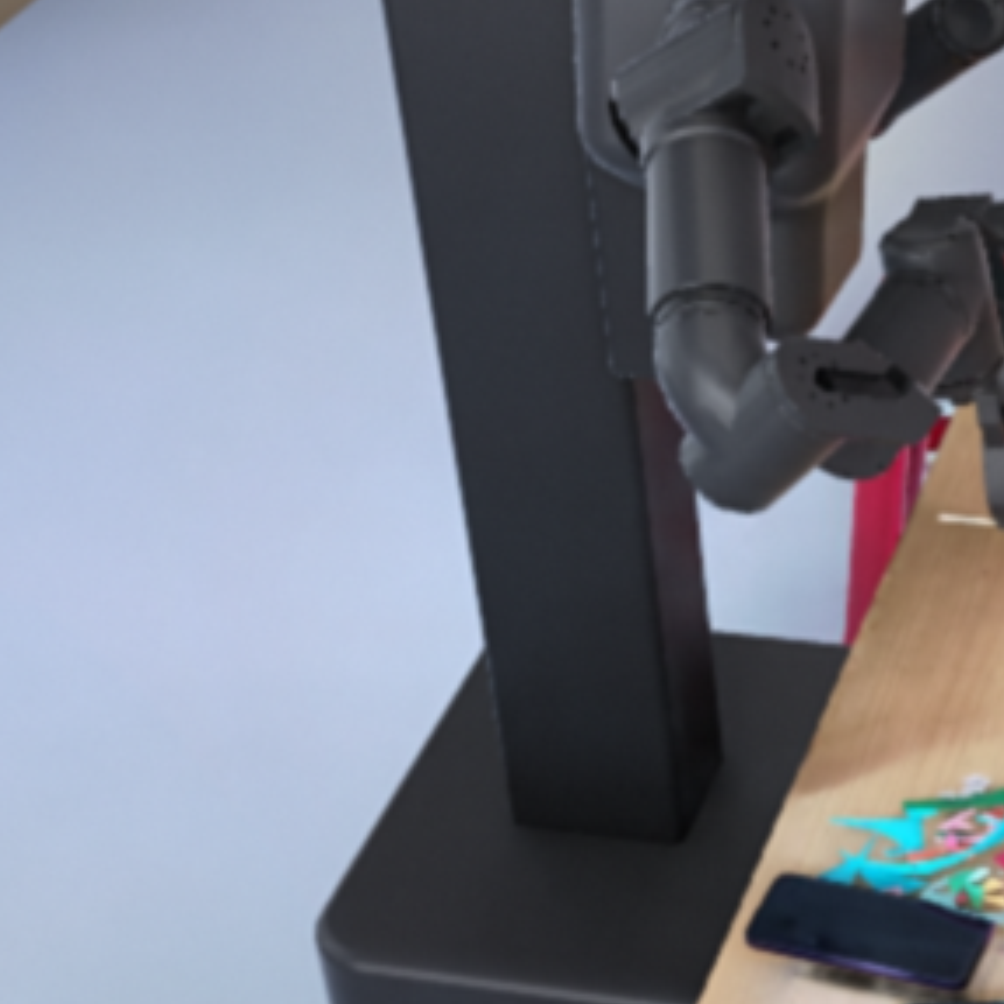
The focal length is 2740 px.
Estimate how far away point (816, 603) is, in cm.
352.8
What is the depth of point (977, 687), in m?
2.13
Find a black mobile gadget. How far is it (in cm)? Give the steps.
Location: (802, 907)
Edge pixels: (755, 907), (982, 954)
Size in pixels = sqrt((982 - 755)^2 + (954 - 907)^2) = 232 px
Physical size: about 16.6 cm
Distance = focal length * physical size / size in pixels = 2740 * 16.6 / 232 = 196.1 cm
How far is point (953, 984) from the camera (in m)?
1.84
